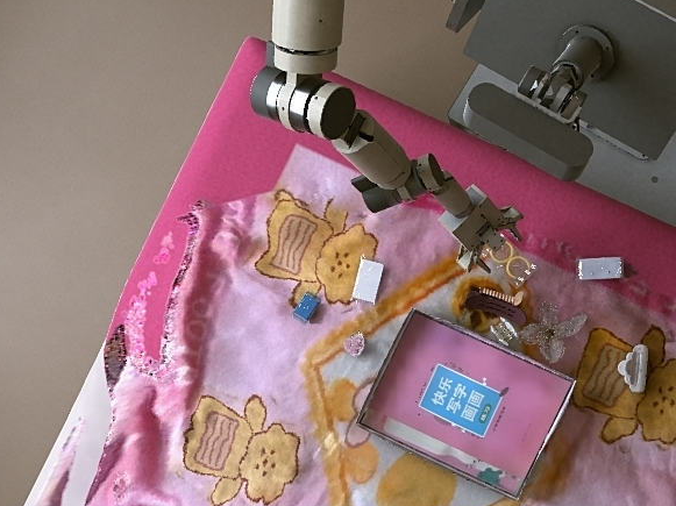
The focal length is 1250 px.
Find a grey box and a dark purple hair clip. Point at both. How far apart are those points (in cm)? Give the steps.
Grey box: at (445, 322), depth: about 222.7 cm
Dark purple hair clip: at (518, 316), depth: about 218.2 cm
Offset across the image: about 12.1 cm
Depth offset = 222.7 - 218.2 = 4.5 cm
Total distance = sqrt(offset across the image^2 + depth offset^2) = sqrt(12.1^2 + 4.5^2) = 12.9 cm
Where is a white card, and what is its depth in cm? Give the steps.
Position in the image: (364, 293)
Opposite edges: (362, 304), (373, 257)
Size in the image = sqrt((373 - 362)^2 + (304 - 257)^2) = 48 px
Actual size: about 8.8 cm
Distance from the camera = focal length * actual size / size in the image = 1250 * 8.8 / 48 = 229.2 cm
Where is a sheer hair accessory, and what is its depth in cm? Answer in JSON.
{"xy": [550, 343], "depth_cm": 217.9}
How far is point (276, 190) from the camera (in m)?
2.301
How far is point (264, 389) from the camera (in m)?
2.293
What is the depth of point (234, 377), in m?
2.306
